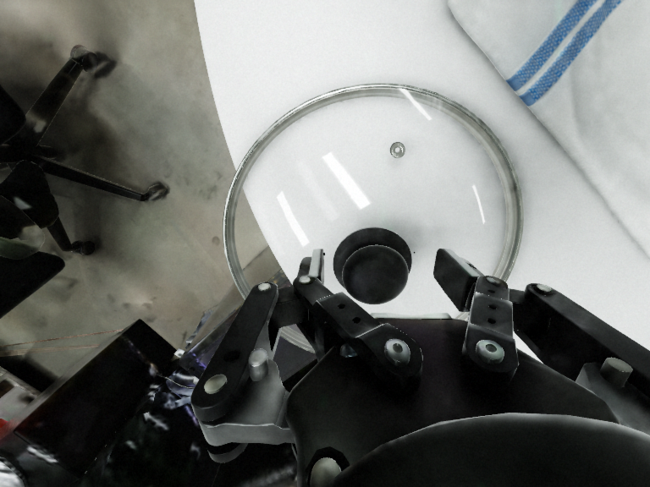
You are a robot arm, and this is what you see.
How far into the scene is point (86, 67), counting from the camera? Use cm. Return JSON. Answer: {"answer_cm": 73.7}
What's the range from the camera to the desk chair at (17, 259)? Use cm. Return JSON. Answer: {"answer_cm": 61.7}
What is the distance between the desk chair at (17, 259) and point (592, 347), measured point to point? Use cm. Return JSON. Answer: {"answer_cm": 101.3}
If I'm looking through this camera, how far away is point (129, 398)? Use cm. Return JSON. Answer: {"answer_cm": 94.4}
